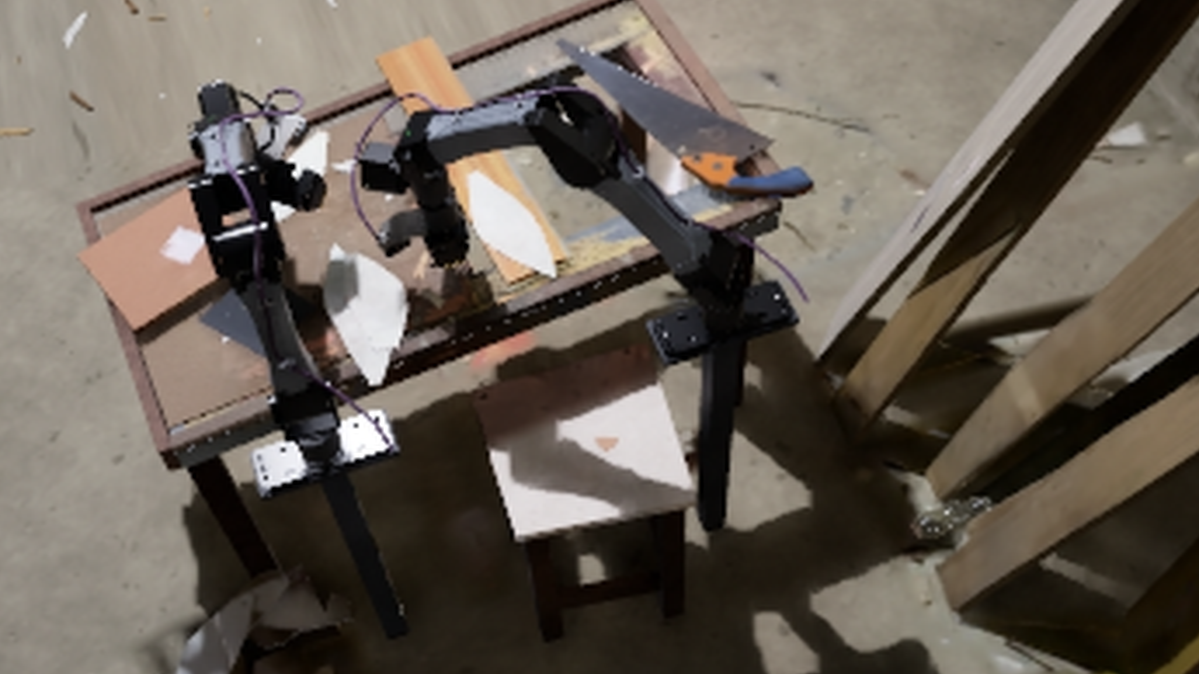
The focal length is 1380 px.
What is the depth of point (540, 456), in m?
2.181
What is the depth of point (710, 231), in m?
1.915
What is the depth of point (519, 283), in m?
2.145
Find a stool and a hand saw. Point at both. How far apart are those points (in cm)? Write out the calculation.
Stool: pixel (557, 432), depth ≈ 219.8 cm
Hand saw: pixel (703, 130), depth ≈ 222.4 cm
Difference across the image ≈ 54.3 cm
Depth difference = 222.4 − 219.8 = 2.6 cm
Distance = √(difference across the image² + depth difference²) = √(54.3² + 2.6²) = 54.4 cm
